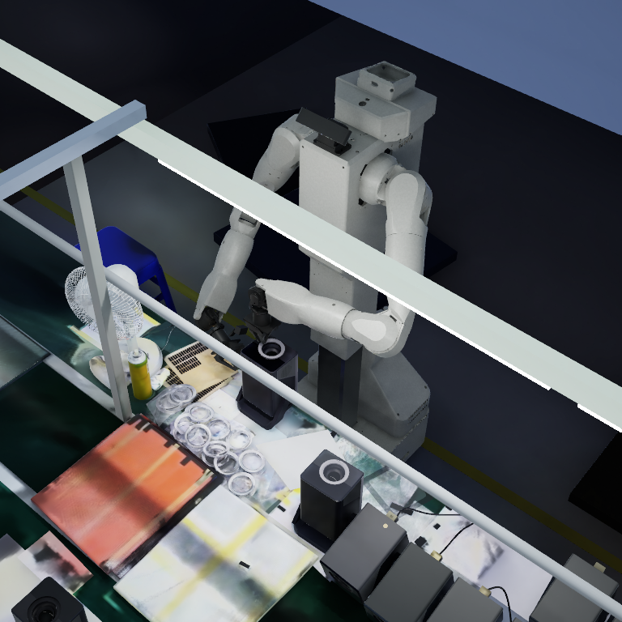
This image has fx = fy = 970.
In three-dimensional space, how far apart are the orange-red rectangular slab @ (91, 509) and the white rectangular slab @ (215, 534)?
39 centimetres

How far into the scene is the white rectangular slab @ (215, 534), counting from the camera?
290 centimetres

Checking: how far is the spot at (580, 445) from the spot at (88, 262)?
232 centimetres

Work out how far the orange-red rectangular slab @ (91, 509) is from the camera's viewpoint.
294 centimetres

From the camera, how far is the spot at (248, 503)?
300 centimetres

